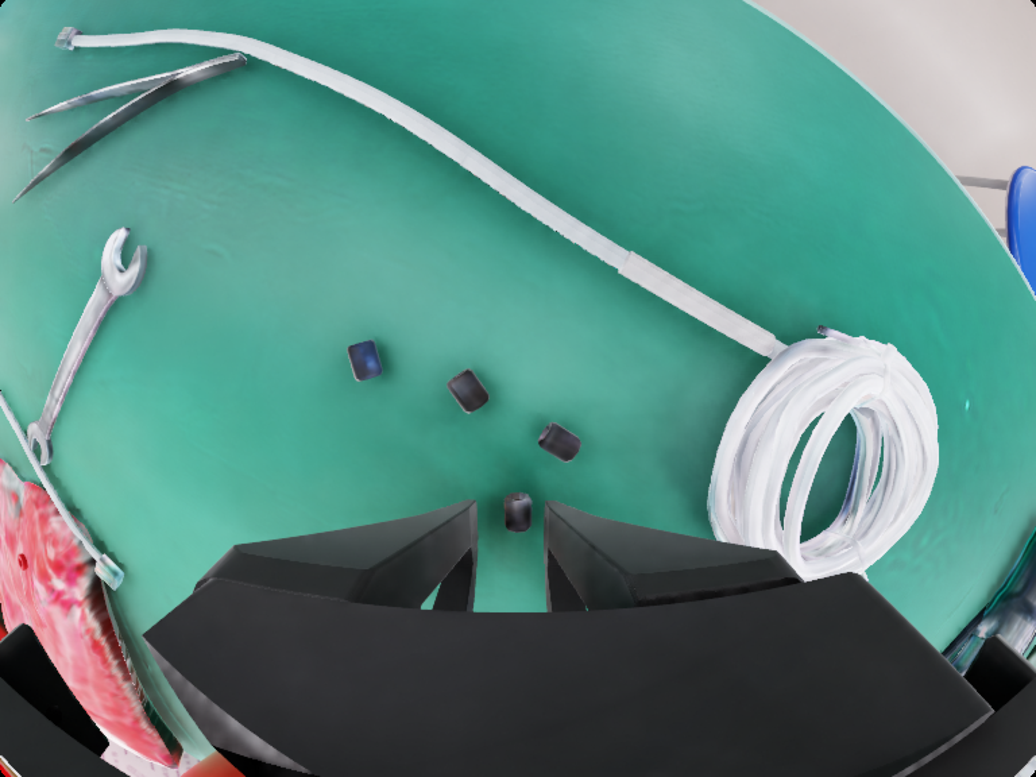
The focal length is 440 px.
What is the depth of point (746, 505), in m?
0.088
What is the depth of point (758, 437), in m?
0.093
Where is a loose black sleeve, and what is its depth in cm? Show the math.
Position in the image: (518, 520)
Endpoints: (518, 492), (518, 532)
Size in pixels = 532 - 492 = 40 px
Real size ≈ 1.1 cm
Depth = focal length · real size / size in pixels = 440 · 1.1 / 40 = 12.1 cm
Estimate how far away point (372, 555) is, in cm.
4.4
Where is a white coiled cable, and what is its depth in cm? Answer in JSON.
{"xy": [907, 418], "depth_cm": 8.5}
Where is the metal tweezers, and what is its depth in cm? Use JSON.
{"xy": [162, 81], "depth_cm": 8.3}
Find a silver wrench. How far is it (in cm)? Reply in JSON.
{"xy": [131, 278], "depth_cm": 9.8}
